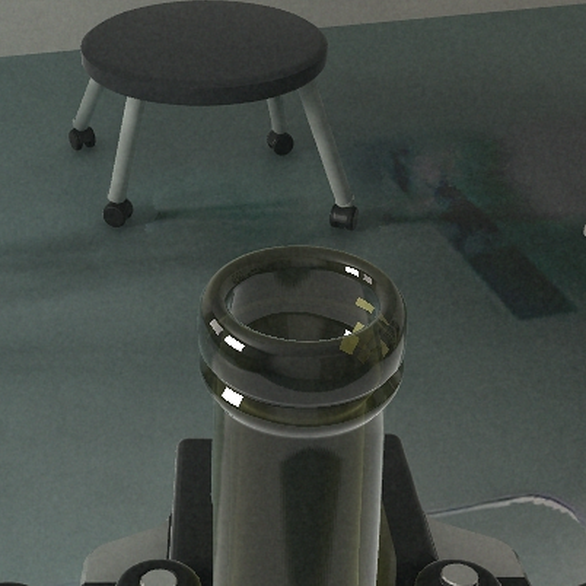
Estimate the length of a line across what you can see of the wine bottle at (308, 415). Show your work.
True size ≈ 2.5 cm
Endpoints: (213, 415), (384, 415)
Apparent size = 384 − 213 = 171 px
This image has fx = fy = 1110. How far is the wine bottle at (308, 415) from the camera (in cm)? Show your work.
Distance from the camera = focal length × true size / apparent size = 1110 × 2.5 / 171 = 16.2 cm
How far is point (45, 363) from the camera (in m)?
1.987
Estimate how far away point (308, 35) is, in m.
2.107
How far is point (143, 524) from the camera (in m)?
1.640
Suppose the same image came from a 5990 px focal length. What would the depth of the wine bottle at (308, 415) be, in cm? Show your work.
Distance from the camera = focal length × true size / apparent size = 5990 × 2.5 / 171 = 87.6 cm
